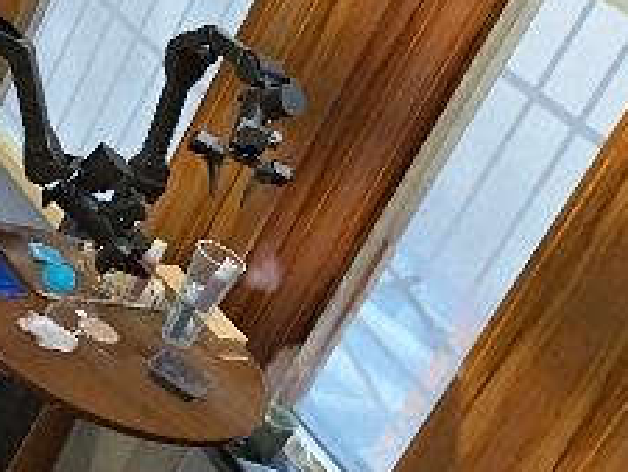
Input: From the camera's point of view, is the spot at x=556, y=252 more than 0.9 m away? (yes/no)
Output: yes
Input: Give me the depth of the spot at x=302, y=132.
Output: 2.44 m
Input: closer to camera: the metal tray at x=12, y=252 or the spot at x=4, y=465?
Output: the metal tray at x=12, y=252
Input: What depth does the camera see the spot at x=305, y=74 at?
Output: 2.46 m
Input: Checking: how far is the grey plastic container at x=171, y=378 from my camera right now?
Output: 2.09 m
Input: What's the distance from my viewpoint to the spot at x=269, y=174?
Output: 2.23 m
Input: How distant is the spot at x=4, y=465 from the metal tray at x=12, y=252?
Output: 0.66 m
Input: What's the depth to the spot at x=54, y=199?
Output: 2.09 m
